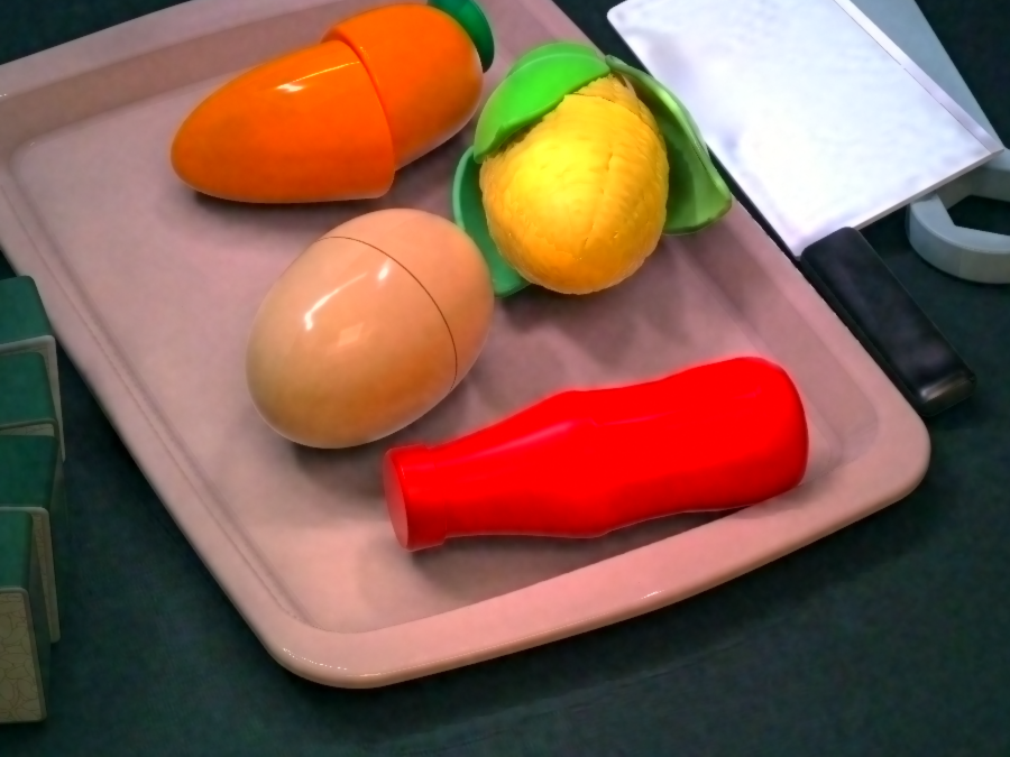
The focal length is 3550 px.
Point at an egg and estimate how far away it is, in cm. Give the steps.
Position in the image: (439, 257)
Opposite edges: (370, 213), (484, 344)
Apparent size = √((484 − 370)² + (344 − 213)²) = 174 px
Physical size ≈ 3.6 cm
Distance = focal length × physical size / apparent size = 3550 × 3.6 / 174 = 73.4 cm
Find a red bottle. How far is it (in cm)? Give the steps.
Position in the image: (534, 454)
Opposite edges: (387, 503), (805, 419)
Apparent size = √((805 − 387)² + (503 − 419)²) = 426 px
Physical size ≈ 8.5 cm
Distance = focal length × physical size / apparent size = 3550 × 8.5 / 426 = 70.8 cm
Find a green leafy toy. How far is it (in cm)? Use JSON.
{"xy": [521, 85], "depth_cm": 76.8}
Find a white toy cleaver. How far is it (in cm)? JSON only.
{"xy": [778, 84], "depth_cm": 82.8}
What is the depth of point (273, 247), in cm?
78.9
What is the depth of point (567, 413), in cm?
70.5
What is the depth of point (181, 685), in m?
0.69
